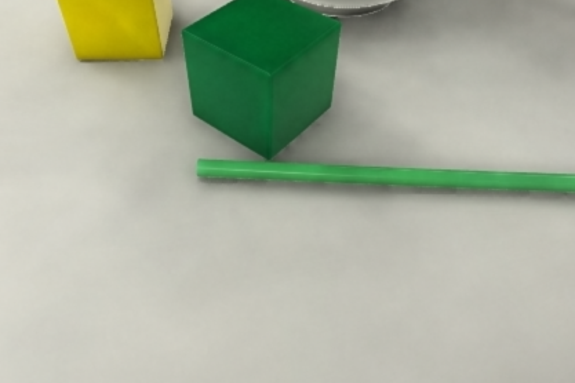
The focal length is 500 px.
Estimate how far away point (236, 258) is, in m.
0.19
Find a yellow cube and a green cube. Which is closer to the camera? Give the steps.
Yellow cube: pixel (134, 6), depth ≈ 25.6 cm
Green cube: pixel (291, 58), depth ≈ 19.8 cm
Comparison: 19.8 < 25.6
Closer to the camera: green cube
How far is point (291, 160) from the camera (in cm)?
22.7
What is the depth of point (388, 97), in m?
0.26
